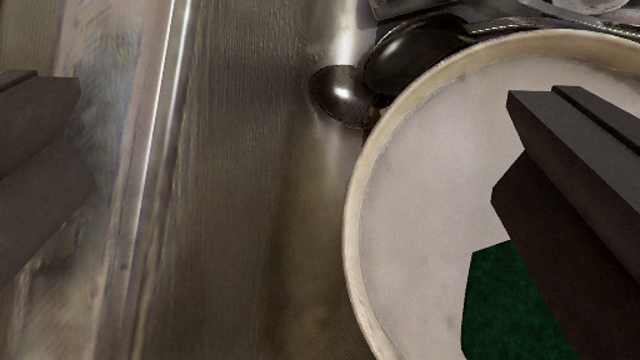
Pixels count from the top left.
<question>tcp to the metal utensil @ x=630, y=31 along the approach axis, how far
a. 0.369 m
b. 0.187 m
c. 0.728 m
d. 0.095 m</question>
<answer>b</answer>
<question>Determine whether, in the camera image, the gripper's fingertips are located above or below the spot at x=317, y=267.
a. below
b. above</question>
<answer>b</answer>
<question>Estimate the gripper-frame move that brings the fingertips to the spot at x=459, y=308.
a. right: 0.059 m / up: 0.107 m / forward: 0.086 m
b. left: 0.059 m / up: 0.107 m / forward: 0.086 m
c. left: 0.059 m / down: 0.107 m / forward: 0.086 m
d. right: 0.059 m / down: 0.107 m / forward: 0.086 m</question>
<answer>d</answer>
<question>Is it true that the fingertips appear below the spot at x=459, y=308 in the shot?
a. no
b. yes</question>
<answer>a</answer>
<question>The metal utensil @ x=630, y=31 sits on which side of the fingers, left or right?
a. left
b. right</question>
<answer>b</answer>
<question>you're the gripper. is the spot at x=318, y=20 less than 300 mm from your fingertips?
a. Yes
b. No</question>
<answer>a</answer>
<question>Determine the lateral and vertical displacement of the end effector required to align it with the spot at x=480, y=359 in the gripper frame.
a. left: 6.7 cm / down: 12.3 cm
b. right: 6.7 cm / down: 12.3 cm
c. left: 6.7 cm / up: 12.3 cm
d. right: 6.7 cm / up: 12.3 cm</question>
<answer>b</answer>
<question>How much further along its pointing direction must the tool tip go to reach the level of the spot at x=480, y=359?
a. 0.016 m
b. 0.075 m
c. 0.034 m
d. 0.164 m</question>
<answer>b</answer>
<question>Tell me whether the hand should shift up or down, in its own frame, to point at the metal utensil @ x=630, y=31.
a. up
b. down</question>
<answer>b</answer>
